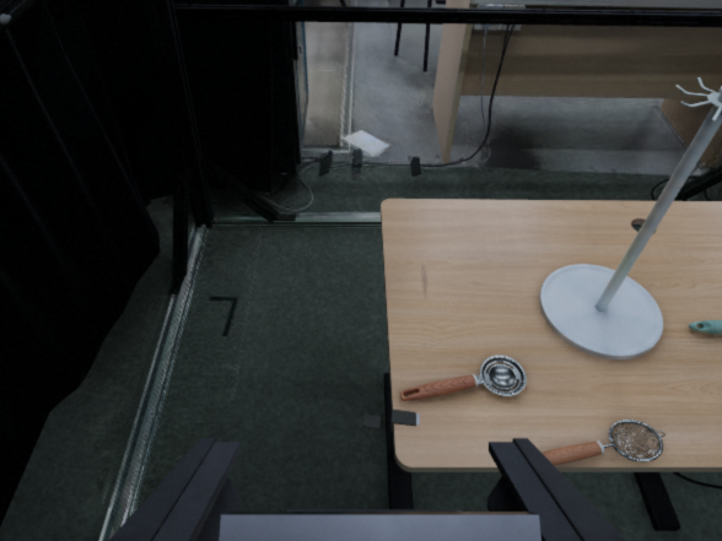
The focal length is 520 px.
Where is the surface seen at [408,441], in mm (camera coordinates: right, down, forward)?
(69, 250, 765)

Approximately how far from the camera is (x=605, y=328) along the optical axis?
0.903m

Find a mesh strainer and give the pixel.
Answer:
(586, 448)

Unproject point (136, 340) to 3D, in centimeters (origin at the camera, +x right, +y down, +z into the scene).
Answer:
(-71.7, 22.4, 167.3)

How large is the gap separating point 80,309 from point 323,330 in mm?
721

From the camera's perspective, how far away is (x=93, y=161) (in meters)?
1.537

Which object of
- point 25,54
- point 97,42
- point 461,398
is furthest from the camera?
point 97,42

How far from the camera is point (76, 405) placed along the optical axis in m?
1.514

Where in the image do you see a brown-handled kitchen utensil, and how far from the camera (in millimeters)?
(500, 373), 845 millimeters

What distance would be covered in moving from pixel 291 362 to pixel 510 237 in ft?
2.765

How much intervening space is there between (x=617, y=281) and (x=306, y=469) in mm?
935

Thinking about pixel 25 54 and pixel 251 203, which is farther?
pixel 251 203

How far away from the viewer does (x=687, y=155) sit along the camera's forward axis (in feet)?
2.271

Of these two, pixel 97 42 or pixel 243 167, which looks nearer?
pixel 97 42

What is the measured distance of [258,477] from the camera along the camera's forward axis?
1.383 m

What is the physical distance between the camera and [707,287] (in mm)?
986

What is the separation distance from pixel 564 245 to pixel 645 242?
0.256m

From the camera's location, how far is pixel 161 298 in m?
1.793

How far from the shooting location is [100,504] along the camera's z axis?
1.327 metres
